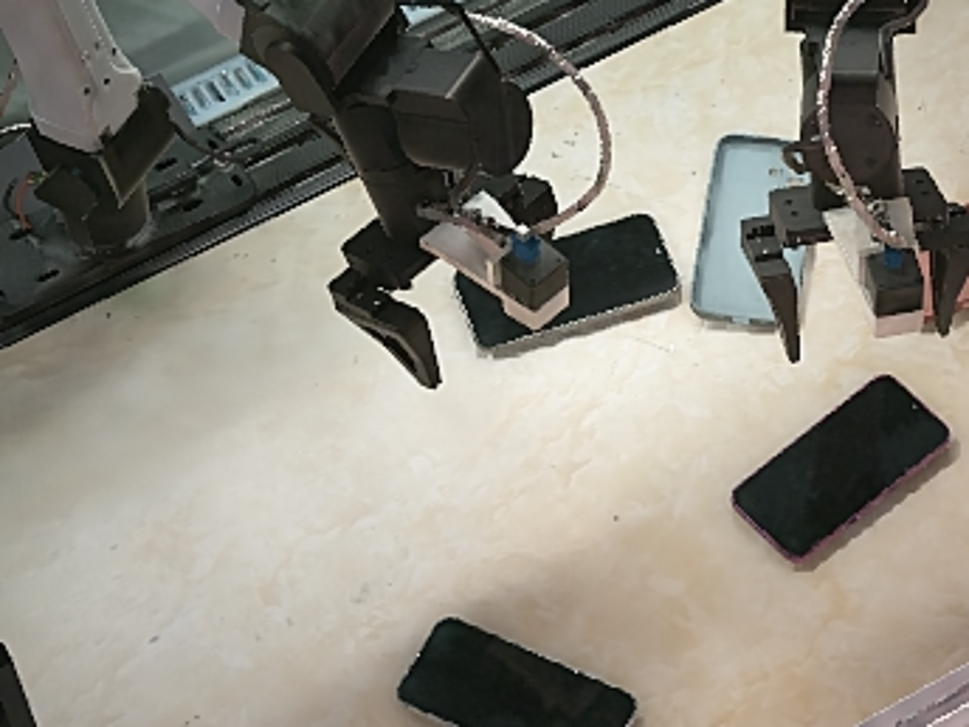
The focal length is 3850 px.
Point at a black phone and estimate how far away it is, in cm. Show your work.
Position in the image: (874, 424)
Edge pixels: (758, 534), (920, 402)
Size in the image = √((920 − 758)² + (534 − 402)²) = 209 px
Physical size ≈ 14.8 cm
Distance from the camera = focal length × physical size / size in the image = 3850 × 14.8 / 209 = 272.6 cm
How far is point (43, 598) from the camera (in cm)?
251.4
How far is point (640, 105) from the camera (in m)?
2.726
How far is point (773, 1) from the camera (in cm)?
277.6
